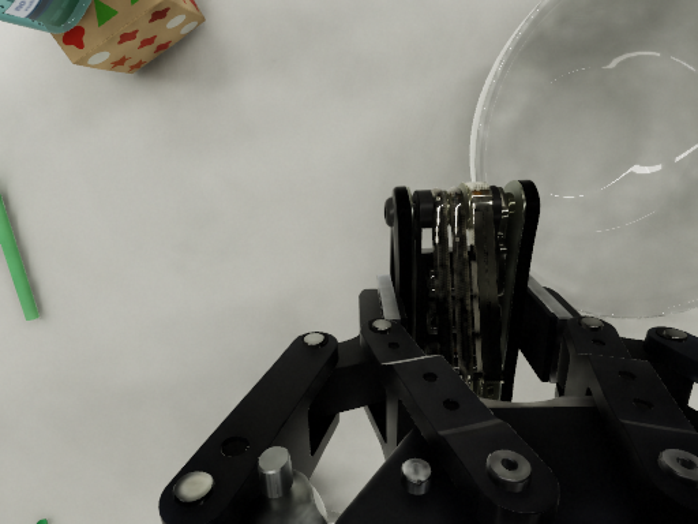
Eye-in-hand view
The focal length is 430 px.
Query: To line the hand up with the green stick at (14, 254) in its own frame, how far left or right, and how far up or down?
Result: 9.9 in left, 0.8 in down
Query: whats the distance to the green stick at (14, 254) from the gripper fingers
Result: About 10.8 in
